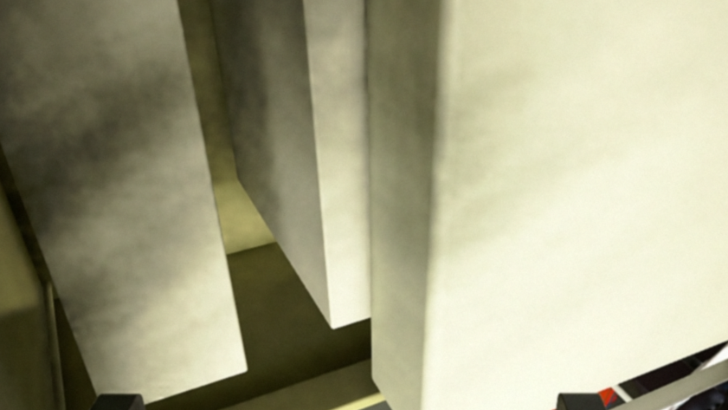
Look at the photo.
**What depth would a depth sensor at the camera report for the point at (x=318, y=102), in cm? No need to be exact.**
Approx. 25 cm

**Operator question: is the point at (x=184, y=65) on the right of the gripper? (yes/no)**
No

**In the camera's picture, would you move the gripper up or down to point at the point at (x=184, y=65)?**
Up

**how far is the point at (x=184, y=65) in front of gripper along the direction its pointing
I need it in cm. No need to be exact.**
Approx. 12 cm

